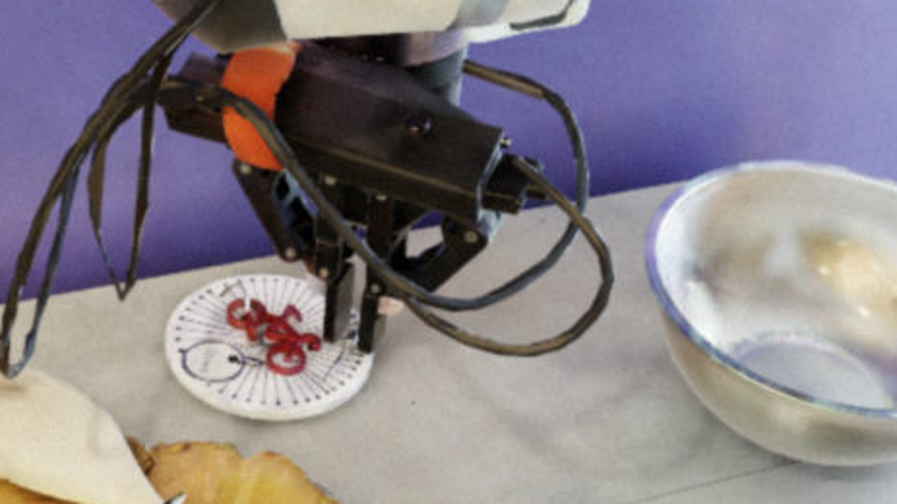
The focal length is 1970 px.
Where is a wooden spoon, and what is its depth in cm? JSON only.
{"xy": [39, 425], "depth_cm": 86.3}
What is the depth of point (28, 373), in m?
0.881
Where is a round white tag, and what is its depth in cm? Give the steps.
Location: (219, 357)
Endpoints: (182, 362), (264, 362)
Span in the image = 264 - 182 = 82 px
Real span ~ 4.0 cm
Distance = focal length * real span / span in the image = 1970 * 4.0 / 82 = 96.1 cm
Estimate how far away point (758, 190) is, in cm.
103.0
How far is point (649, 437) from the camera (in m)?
0.979
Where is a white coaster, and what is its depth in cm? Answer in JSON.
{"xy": [198, 313], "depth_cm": 99.2}
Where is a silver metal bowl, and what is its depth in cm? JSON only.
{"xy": [803, 346], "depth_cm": 104.2}
